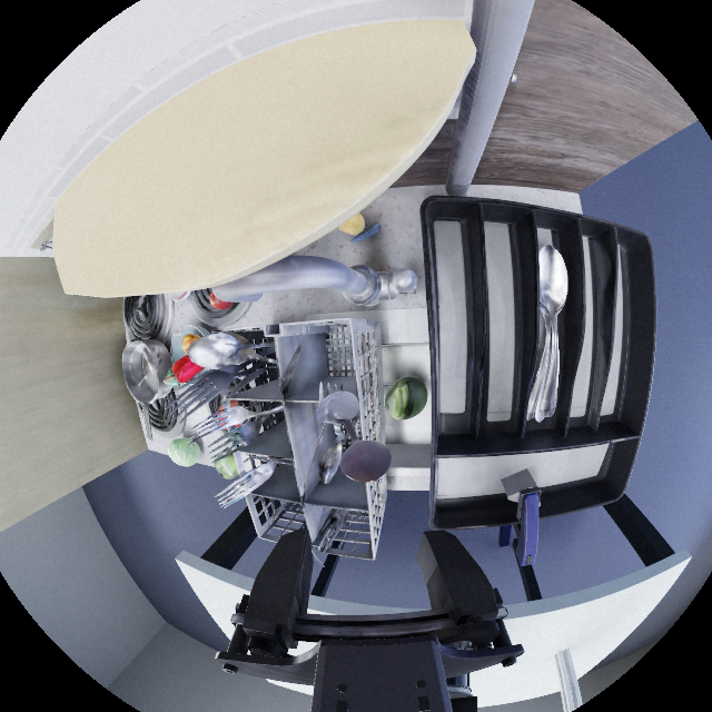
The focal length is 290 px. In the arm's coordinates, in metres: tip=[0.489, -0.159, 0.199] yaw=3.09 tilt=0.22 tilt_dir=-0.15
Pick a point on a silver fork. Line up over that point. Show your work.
Silver fork: pixel (260, 471)
Spot straight below the gripper: (403, 396)
Error right in the picture ≈ -0.141 m
Error up in the picture ≈ -0.063 m
Picture right, in the arm's axes = (cos(yaw), sin(yaw)) = (cos(3.09), sin(3.09)) = (-0.999, 0.052)
Picture up, in the arm's axes = (-sin(yaw), cos(yaw)) = (-0.052, -0.999)
Move = error right × picture right + error up × picture up = -0.141 × (-0.999, 0.052) + (-0.063) × (-0.052, -0.999) = (0.144, 0.056) m
New position = tip + move = (0.489, -0.159) + (0.144, 0.056) = (0.633, -0.103) m
Distance to move = √(0.144² + 0.056²) = 0.155 m
Lined up before moving (within 0.02 m)? 0.155 ≥ 0.02, so no
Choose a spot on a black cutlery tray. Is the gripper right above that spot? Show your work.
Black cutlery tray: pixel (476, 393)
Spot straight below the gripper: (403, 396)
Error right in the picture ≈ 0.087 m
Error up in the picture ≈ 0.015 m
Picture right, in the arm's axes = (cos(yaw), sin(yaw)) = (cos(3.09), sin(3.09)) = (-0.999, 0.052)
Picture up, in the arm's axes = (-sin(yaw), cos(yaw)) = (-0.052, -0.999)
Move = error right × picture right + error up × picture up = 0.087 × (-0.999, 0.052) + 0.015 × (-0.052, -0.999) = (-0.088, -0.010) m
New position = tip + move = (0.489, -0.159) + (-0.088, -0.010) = (0.401, -0.169) m
Distance to move = √((-0.088)² + (-0.010)²) = 0.089 m
Lined up (within 0.02 m)? 0.089 ≥ 0.02, so no
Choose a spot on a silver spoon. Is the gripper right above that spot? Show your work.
Silver spoon: pixel (550, 302)
Spot straight below the gripper: (403, 396)
Error right in the picture ≈ 0.170 m
Error up in the picture ≈ 0.124 m
Picture right, in the arm's axes = (cos(yaw), sin(yaw)) = (cos(3.09), sin(3.09)) = (-0.999, 0.052)
Picture up, in the arm's axes = (-sin(yaw), cos(yaw)) = (-0.052, -0.999)
Move = error right × picture right + error up × picture up = 0.170 × (-0.999, 0.052) + 0.124 × (-0.052, -0.999) = (-0.176, -0.115) m
New position = tip + move = (0.489, -0.159) + (-0.176, -0.115) = (0.313, -0.274) m
Distance to move = √((-0.176)² + (-0.115)²) = 0.210 m
Lined up (within 0.02 m)? 0.210 ≥ 0.02, so no
